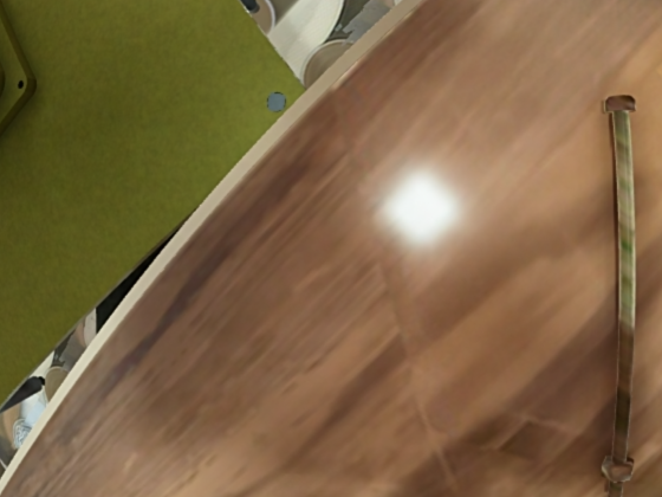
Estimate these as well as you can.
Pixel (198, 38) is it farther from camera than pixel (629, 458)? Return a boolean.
true
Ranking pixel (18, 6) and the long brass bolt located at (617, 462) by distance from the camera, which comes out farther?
pixel (18, 6)
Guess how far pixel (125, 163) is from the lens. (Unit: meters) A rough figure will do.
0.34
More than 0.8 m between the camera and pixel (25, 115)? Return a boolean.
false
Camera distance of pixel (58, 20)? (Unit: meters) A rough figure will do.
0.34
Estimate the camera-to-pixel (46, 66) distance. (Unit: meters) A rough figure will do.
0.34
